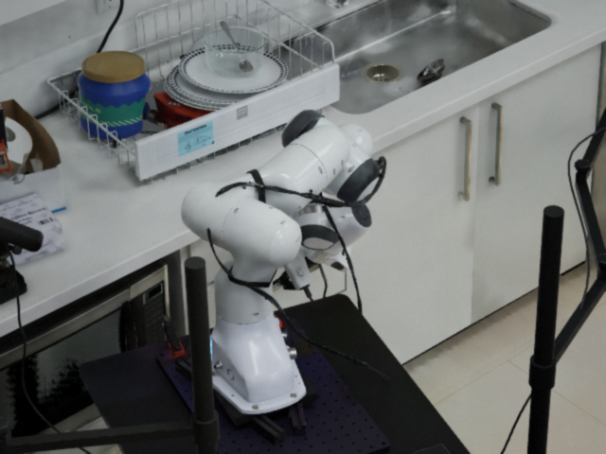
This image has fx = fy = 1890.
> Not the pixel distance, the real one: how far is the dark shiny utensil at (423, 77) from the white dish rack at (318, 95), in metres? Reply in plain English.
0.55 m
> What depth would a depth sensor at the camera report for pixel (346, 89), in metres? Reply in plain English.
The depth is 4.93 m.
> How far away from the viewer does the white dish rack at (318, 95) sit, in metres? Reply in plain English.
That's 4.50 m.
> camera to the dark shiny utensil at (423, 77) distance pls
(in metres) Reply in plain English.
4.97 m, roughly.
